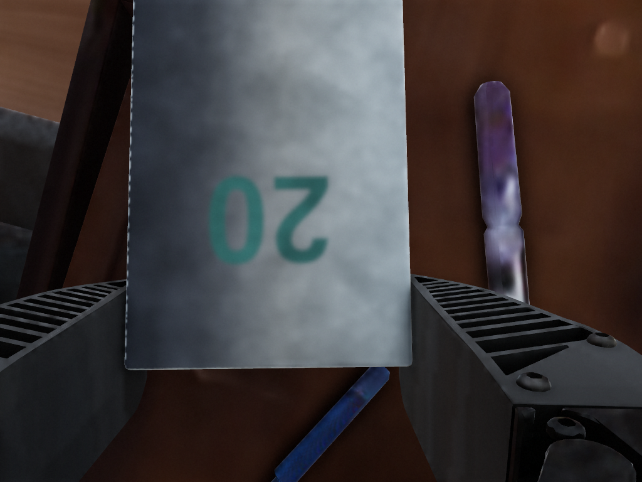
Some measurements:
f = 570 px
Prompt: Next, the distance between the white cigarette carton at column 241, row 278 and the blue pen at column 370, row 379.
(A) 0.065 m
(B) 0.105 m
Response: B

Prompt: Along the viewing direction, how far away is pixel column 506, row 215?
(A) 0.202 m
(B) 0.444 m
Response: A

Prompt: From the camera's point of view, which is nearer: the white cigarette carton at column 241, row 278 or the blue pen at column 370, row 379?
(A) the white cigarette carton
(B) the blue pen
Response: A

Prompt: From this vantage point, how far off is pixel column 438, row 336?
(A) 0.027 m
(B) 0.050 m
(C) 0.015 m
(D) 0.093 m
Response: D

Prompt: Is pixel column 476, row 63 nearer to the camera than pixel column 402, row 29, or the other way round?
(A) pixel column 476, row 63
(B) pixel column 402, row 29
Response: B

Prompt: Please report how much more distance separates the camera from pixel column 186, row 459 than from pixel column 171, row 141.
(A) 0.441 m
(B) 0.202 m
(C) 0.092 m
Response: C

